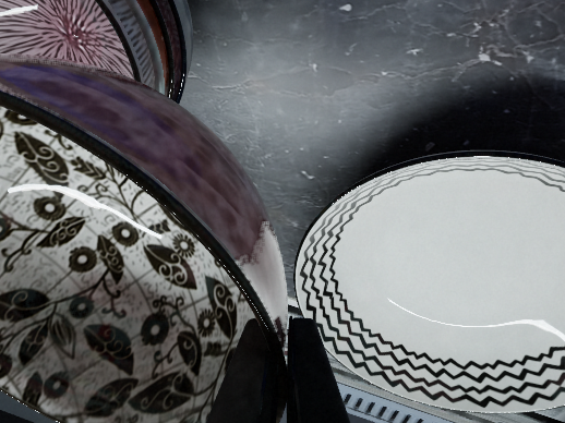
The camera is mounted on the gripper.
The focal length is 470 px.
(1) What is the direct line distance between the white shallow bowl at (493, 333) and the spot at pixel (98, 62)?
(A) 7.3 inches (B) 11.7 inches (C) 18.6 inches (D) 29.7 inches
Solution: (B) 11.7 inches
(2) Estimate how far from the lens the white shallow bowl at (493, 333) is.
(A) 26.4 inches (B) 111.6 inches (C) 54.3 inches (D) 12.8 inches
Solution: (D) 12.8 inches
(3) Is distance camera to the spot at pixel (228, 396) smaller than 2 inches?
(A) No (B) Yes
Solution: (A) No
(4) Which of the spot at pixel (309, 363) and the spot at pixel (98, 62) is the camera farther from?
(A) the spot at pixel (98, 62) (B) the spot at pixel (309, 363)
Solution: (A) the spot at pixel (98, 62)
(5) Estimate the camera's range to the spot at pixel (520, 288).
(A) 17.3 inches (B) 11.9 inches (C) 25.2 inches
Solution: (B) 11.9 inches
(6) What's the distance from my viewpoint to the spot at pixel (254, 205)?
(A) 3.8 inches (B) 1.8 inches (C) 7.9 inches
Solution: (A) 3.8 inches
